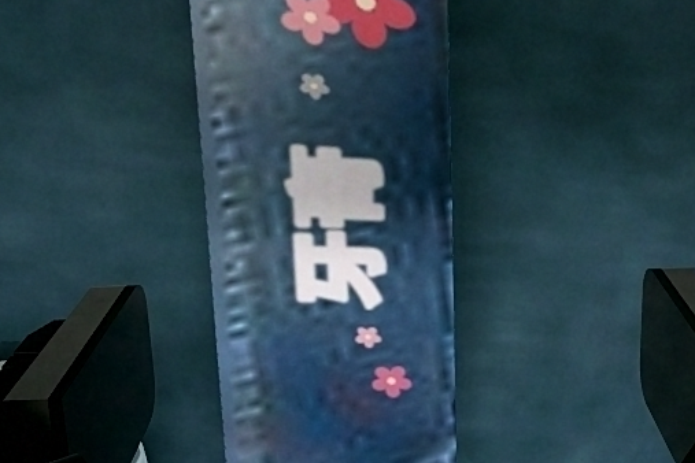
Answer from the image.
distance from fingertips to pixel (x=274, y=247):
6 cm
